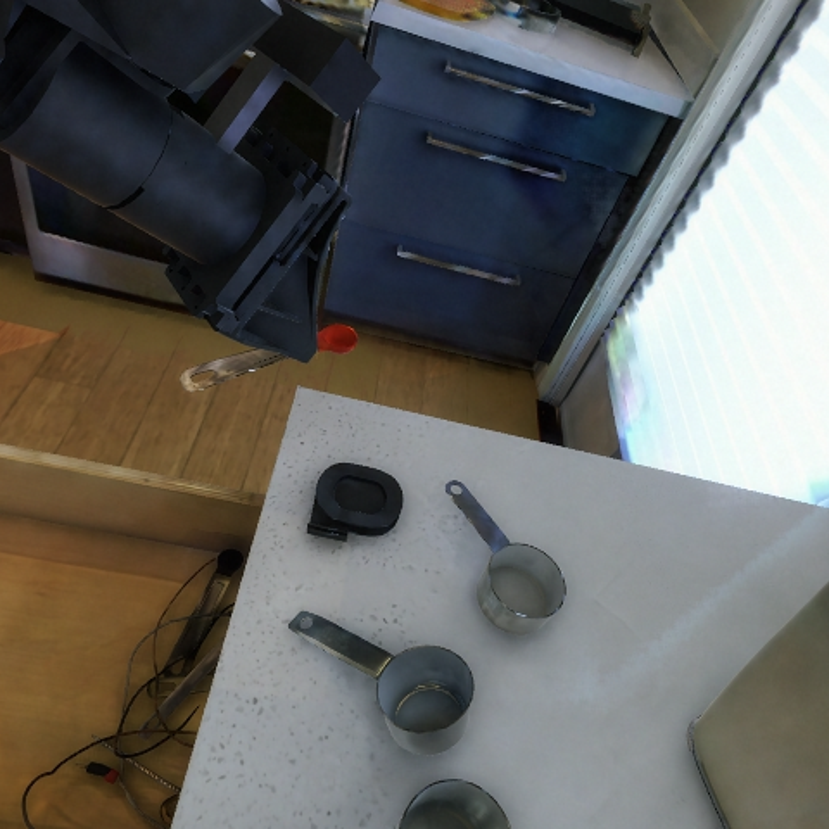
the drawer @ <482, 87> measured width: 0.151 metres
distance from camera to the small steel measuring cup @ <525, 579>: 0.478 metres
closest between the drawer @ <482, 87> and the steel measuring cup @ <408, 691>: the steel measuring cup
length of the drawer @ <482, 87>: 0.649 metres
range to the measuring spoon @ <234, 367>: 0.405 metres
